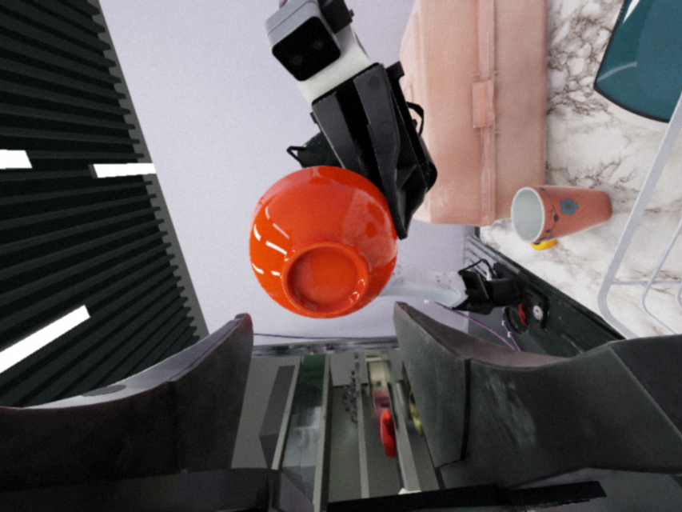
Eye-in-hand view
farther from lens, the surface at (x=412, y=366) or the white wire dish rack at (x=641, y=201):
white wire dish rack at (x=641, y=201)
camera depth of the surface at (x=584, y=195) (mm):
394
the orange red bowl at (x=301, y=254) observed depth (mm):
162
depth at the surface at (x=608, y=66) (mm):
346
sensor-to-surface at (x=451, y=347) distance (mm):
85
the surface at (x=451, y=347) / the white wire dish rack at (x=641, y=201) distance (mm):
286
